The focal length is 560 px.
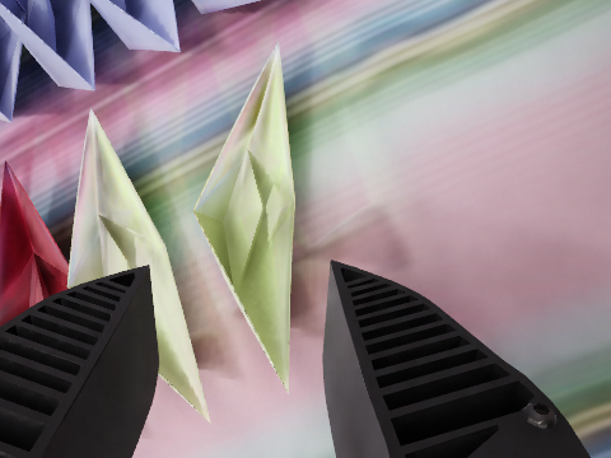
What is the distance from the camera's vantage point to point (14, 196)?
16.1 cm

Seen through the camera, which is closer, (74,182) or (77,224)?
(77,224)

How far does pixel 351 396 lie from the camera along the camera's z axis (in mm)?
81

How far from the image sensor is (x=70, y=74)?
0.159 meters

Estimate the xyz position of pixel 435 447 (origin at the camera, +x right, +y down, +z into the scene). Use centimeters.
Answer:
(1.5, 2.5, 6.3)

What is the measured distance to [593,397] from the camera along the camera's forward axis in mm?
142

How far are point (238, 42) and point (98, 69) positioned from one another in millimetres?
47

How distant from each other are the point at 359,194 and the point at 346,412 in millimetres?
87

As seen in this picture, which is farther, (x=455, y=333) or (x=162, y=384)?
(x=162, y=384)

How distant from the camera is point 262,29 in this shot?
174 mm

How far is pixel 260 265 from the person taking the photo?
0.156 meters

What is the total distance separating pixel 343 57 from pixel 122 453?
12.5 centimetres

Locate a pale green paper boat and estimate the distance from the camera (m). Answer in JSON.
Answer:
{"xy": [234, 196], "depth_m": 0.162}

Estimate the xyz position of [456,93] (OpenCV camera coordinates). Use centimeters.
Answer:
(4.2, -3.7, 16.1)

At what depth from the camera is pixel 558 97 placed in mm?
156

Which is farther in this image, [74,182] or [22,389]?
[74,182]

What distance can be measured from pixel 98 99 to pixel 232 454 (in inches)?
4.64

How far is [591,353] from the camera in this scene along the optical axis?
144 mm
